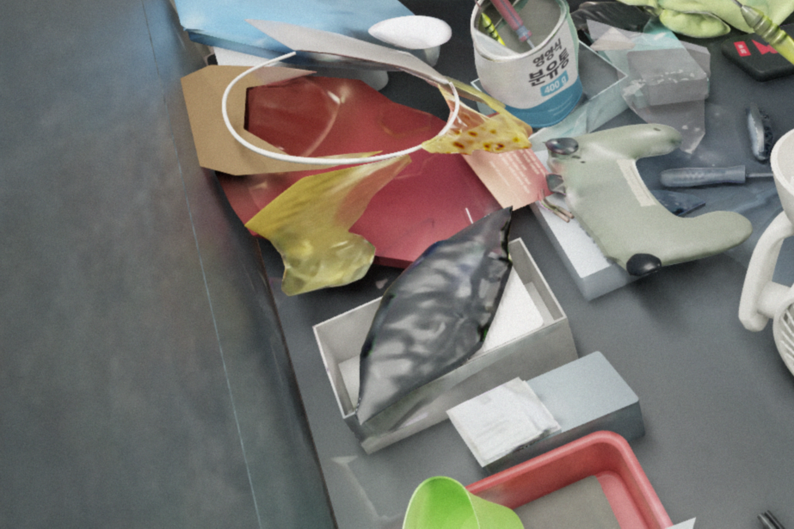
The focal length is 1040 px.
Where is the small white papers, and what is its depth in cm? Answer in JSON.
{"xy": [490, 435], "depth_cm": 78.9}
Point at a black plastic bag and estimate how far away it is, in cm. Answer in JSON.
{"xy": [409, 348], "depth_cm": 83.0}
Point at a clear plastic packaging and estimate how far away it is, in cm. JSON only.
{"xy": [674, 74], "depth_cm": 97.6}
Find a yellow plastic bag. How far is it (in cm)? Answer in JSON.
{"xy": [323, 236], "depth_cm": 90.9}
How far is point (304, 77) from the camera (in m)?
0.996
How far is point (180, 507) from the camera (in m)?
0.509
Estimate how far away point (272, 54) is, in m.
1.076
